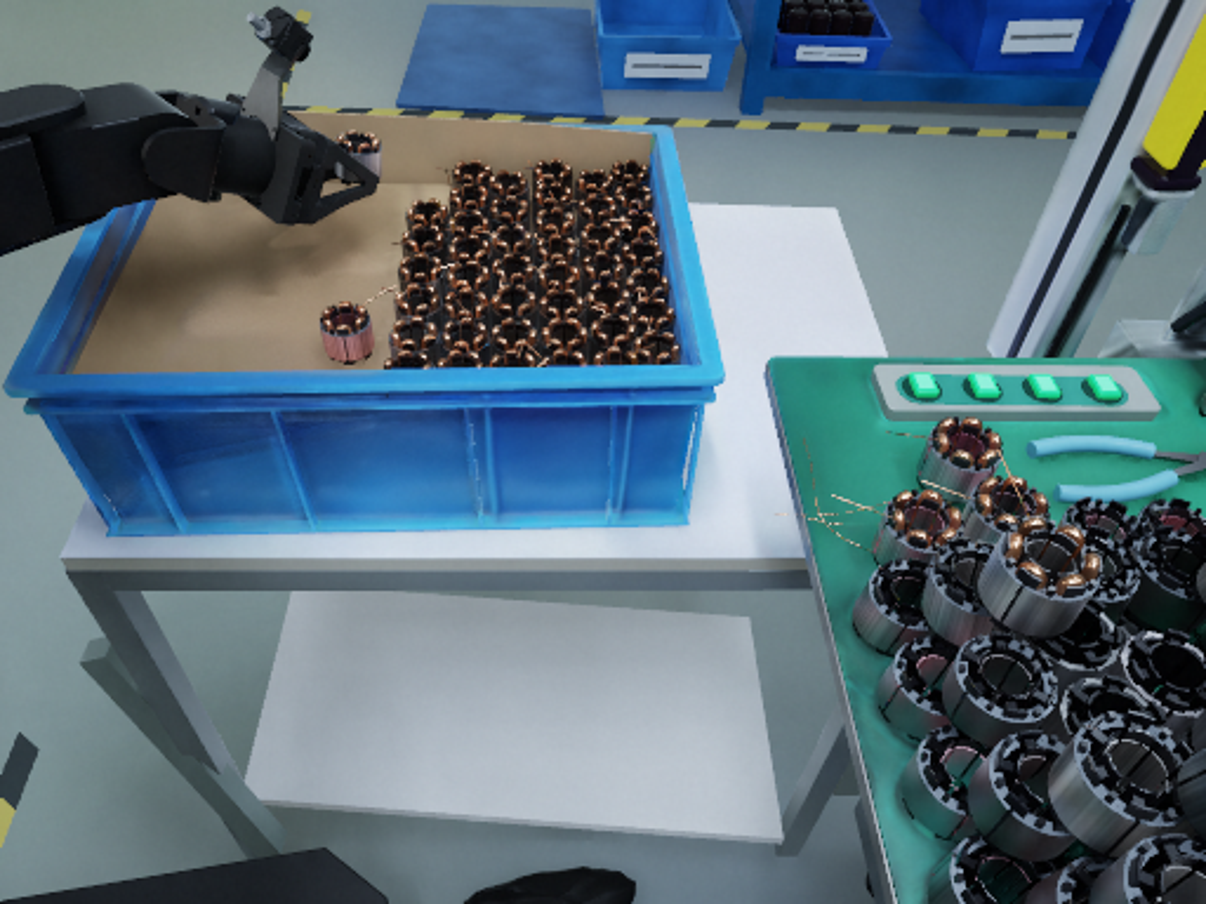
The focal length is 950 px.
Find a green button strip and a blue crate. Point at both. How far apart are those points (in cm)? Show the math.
Green button strip: at (896, 399), depth: about 54.7 cm
Blue crate: at (441, 436), depth: about 68.8 cm
Offset in the image plane: about 28.5 cm
Depth offset = 68.8 - 54.7 = 14.1 cm
Straight-line distance = sqrt(offset in the image plane^2 + depth offset^2) = sqrt(28.5^2 + 14.1^2) = 31.8 cm
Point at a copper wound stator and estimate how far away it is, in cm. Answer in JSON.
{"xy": [361, 149], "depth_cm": 75.7}
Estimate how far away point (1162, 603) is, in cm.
39.9
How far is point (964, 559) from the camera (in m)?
0.400
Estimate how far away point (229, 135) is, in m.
0.665
